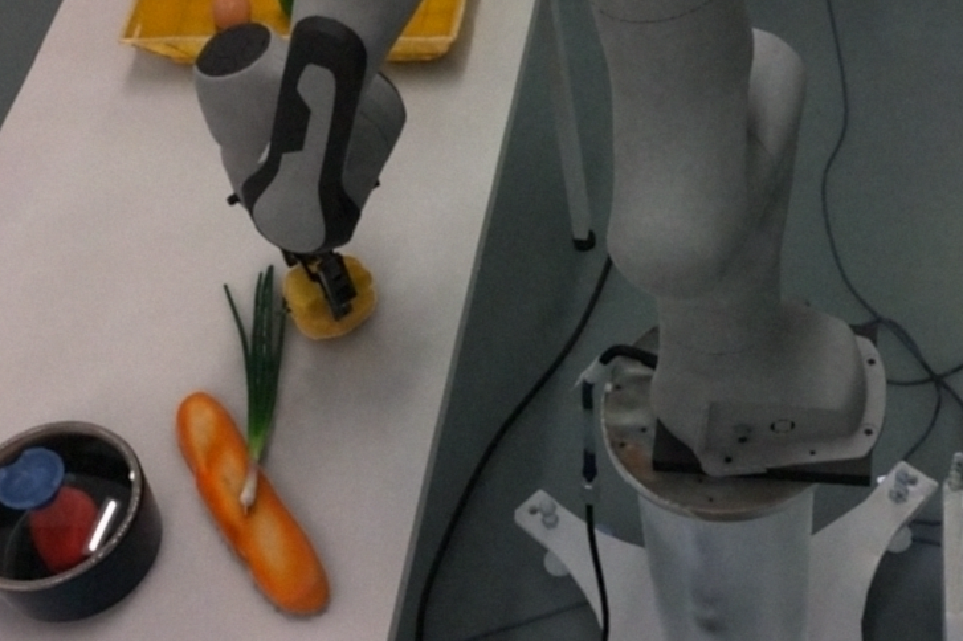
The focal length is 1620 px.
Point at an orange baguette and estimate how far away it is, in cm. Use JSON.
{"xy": [212, 441], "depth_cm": 155.8}
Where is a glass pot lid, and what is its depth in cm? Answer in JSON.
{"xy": [88, 486], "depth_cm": 146.0}
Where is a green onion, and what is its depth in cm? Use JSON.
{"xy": [253, 386], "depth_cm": 161.2}
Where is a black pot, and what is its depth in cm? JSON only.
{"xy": [142, 541], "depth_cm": 147.7}
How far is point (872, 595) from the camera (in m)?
2.239
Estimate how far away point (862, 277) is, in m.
2.578
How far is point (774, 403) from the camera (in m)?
1.461
